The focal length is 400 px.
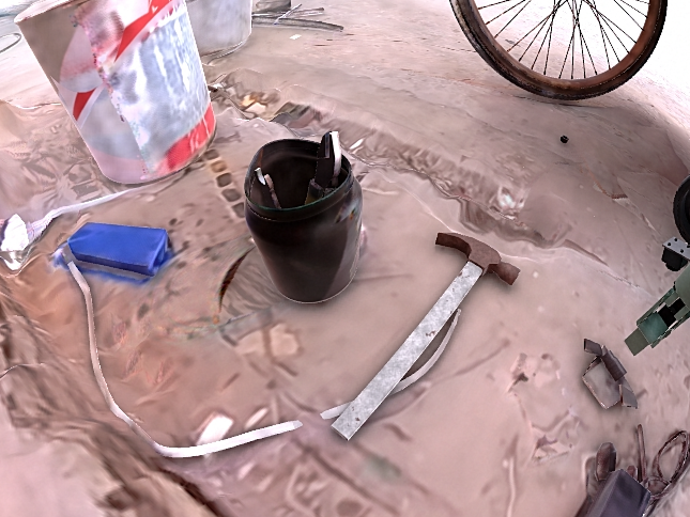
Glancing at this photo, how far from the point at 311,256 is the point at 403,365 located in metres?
0.16

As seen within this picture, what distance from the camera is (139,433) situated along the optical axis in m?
0.34

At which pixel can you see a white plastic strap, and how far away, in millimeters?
(277,428), 394 millimeters

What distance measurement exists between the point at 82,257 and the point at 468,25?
0.84 m

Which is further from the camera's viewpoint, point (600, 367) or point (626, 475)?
point (600, 367)

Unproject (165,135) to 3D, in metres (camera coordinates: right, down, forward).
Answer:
(-0.284, -0.195, 0.569)

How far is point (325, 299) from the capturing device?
49.0 centimetres

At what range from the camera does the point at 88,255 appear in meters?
0.51

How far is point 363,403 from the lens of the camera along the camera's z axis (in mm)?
401

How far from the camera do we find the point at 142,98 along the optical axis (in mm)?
501

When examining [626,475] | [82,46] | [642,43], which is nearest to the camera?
[626,475]

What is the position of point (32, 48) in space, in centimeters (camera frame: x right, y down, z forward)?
(-45.8, -30.5, 40.2)

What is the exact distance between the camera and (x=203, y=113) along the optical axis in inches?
24.62

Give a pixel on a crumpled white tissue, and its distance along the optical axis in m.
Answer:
(11, 235), 0.522 m

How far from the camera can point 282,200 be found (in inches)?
19.39

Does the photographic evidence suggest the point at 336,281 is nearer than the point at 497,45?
Yes

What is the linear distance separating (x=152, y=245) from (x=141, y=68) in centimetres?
25.5

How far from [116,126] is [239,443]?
1.577 ft

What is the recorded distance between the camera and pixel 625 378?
1.358 feet

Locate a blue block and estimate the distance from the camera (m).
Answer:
[94,239], 0.524 m
